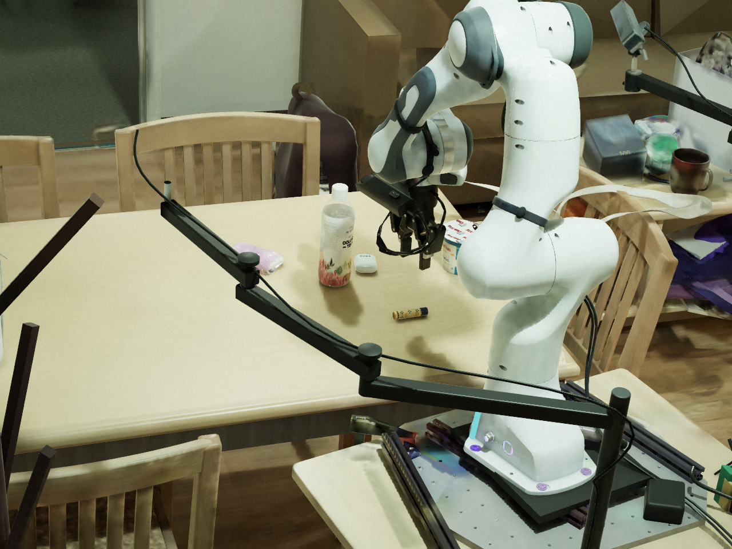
What is the distance between the camera and the bag at (686, 209) in feet? A rough figure will do.
10 ft
What is the distance between the camera and the plastic bottle at (334, 220) in feet? A rough figure will do.
9 ft
What is the distance between the camera and the surface at (540, 514) in feet? A rough figure will do.
7 ft
What is the distance between the camera and the surface at (522, 219) in feet? A rough figure will do.
7 ft
What is the distance between the camera and the surface at (252, 535) in feet? A rough figure will do.
11 ft
What is the distance between the camera and the surface at (717, 230) in feet? A rough figure will do.
14 ft
